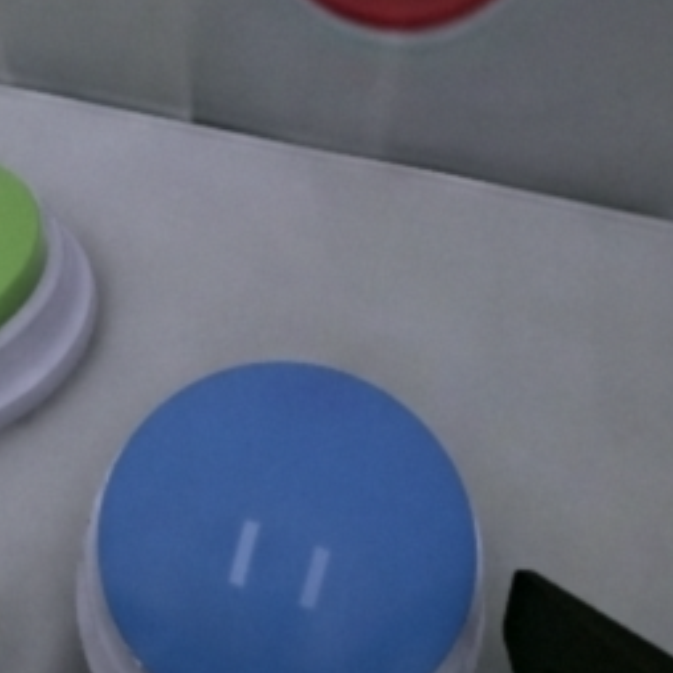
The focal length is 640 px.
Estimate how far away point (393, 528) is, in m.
0.11
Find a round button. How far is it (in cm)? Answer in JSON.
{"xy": [200, 584], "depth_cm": 10.5}
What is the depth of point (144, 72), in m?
0.24
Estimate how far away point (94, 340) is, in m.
0.18
